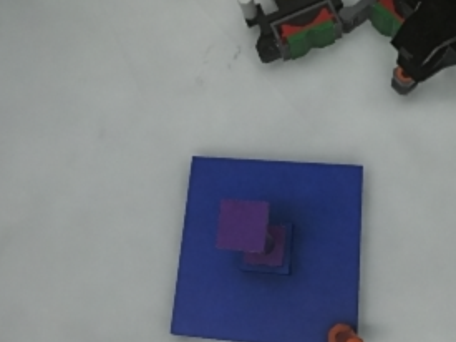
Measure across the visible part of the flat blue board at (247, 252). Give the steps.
Physical size: about 14.5 cm
Edges: (180, 249), (359, 259)
Apparent size = sqrt((359 - 180)^2 + (259 - 249)^2) = 179 px
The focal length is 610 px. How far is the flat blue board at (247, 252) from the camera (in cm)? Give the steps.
Distance = focal length * physical size / apparent size = 610 * 14.5 / 179 = 49.4 cm
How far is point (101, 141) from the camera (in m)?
0.563
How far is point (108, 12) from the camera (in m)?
0.608
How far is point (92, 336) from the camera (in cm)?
50.6
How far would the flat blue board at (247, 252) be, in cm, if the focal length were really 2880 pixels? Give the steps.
Distance = focal length * physical size / apparent size = 2880 * 14.5 / 179 = 233.3 cm
